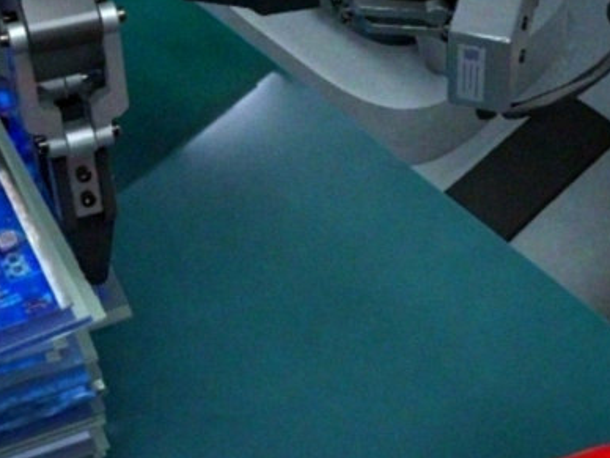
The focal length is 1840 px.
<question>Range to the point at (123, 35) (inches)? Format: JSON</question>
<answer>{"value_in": 35.1}</answer>
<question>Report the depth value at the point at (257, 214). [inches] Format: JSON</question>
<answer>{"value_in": 32.9}</answer>
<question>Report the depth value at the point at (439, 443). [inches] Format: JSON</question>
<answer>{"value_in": 30.5}</answer>
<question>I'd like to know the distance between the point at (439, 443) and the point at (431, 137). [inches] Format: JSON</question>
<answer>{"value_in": 21.6}</answer>
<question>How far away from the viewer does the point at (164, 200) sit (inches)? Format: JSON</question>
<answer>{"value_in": 33.0}</answer>
